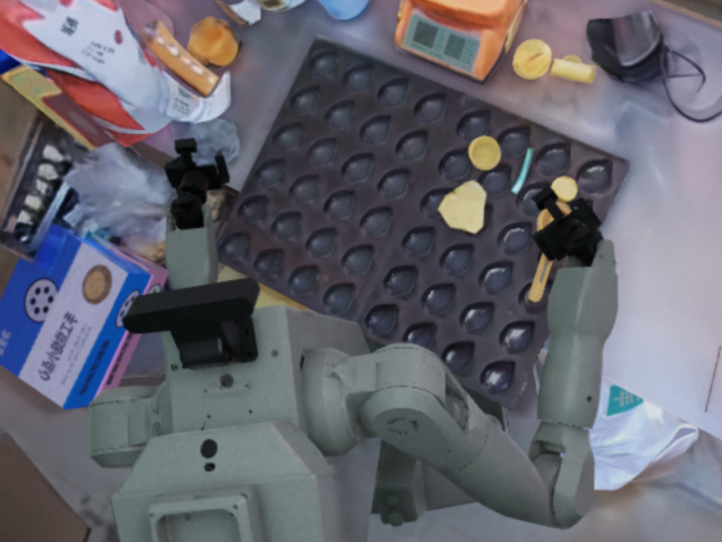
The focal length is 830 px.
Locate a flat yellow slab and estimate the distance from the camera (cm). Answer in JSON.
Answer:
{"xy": [465, 216], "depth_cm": 186.4}

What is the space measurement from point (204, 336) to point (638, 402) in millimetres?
1313

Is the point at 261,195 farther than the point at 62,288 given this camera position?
No

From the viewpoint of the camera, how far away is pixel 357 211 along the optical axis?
1.94 meters

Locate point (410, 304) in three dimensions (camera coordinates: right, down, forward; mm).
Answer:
(111, 76, 1886)

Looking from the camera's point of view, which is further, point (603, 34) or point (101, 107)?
point (101, 107)

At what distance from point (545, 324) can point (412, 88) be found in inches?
24.61

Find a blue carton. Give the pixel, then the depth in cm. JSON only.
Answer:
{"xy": [36, 311], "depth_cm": 225.6}

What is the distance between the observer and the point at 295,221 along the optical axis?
78.66 inches

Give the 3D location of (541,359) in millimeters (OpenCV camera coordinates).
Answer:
(441, 215, 2035)

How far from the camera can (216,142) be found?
80.43 inches

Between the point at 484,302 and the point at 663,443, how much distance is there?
58.9cm

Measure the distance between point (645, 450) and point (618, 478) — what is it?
0.304 feet

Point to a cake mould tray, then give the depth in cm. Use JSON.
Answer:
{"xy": [356, 155], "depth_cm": 196.8}

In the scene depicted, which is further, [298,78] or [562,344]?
[298,78]

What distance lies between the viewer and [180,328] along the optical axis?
1059mm

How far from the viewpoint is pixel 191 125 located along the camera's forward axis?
6.805ft

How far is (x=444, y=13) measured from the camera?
74.16 inches

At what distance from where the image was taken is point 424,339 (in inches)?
74.36

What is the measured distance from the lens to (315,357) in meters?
1.19
